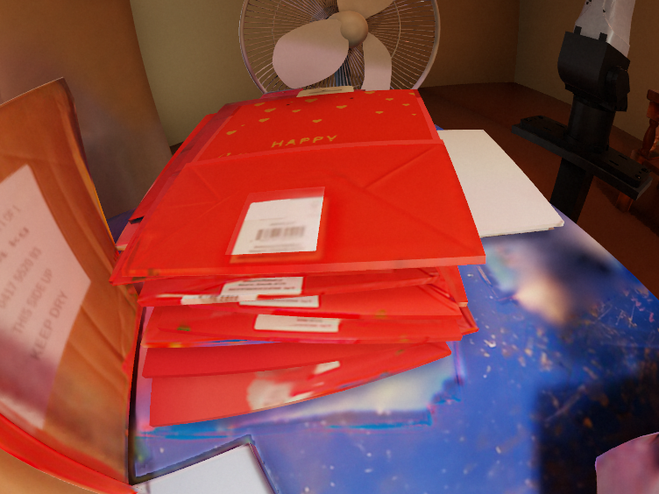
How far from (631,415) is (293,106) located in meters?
0.371

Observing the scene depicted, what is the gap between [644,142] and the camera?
71.7 centimetres

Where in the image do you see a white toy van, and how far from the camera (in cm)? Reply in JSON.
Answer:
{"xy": [627, 477], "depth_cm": 5.4}

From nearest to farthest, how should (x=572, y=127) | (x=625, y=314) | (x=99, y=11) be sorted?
(x=625, y=314), (x=572, y=127), (x=99, y=11)

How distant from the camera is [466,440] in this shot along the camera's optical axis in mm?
134

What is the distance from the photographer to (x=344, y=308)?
0.167 meters

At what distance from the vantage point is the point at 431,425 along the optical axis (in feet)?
0.474

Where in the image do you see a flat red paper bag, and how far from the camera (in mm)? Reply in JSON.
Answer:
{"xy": [206, 399], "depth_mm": 166}

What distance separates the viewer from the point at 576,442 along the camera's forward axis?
0.365ft

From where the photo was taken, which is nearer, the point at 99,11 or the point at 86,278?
the point at 86,278

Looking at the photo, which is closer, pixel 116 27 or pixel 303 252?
pixel 303 252

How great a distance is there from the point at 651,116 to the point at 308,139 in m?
1.306

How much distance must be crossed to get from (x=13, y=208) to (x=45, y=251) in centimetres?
3.0

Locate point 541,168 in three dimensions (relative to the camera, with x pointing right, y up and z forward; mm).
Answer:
(989, 379, 1229)

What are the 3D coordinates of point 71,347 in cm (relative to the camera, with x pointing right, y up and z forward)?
(-13.9, -5.2, 12.5)

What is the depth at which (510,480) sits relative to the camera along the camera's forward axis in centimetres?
11.0

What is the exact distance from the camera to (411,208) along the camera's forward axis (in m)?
0.156

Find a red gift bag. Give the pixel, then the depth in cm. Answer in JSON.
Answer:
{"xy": [383, 197], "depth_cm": 16.4}

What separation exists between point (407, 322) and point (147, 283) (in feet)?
0.543

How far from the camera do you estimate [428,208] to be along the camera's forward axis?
0.154m
